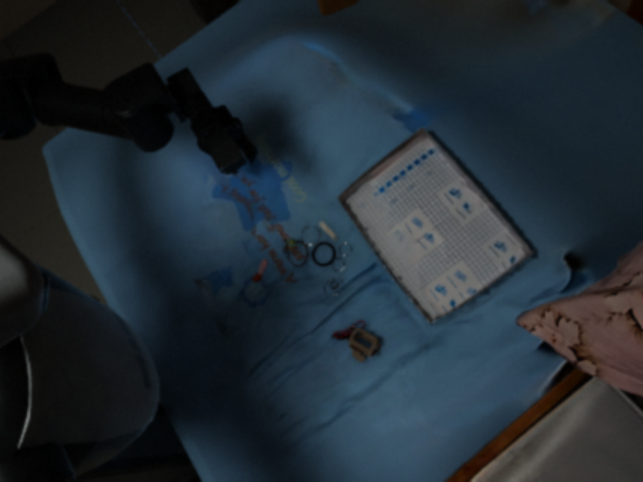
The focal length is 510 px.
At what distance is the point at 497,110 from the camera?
3.998 ft

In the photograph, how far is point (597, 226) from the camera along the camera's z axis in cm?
104.2

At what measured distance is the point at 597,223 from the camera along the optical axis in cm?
104.8

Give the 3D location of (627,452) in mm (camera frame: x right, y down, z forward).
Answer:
(494, 342, 821)

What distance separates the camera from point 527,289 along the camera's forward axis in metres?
0.990

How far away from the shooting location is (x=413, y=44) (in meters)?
1.347

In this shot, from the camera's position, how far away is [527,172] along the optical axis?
1.104 m

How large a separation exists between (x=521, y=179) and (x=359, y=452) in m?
0.649

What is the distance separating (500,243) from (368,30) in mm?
681

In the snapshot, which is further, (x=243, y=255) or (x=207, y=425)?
(x=243, y=255)

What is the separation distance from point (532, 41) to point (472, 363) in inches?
35.21

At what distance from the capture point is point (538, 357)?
92.0 cm

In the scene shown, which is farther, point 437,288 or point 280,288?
point 280,288

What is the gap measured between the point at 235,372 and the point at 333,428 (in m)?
0.240

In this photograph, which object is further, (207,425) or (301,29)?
(301,29)

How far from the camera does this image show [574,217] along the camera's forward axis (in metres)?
1.046

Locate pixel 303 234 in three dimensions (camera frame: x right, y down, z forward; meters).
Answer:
(-0.041, -0.016, 1.171)
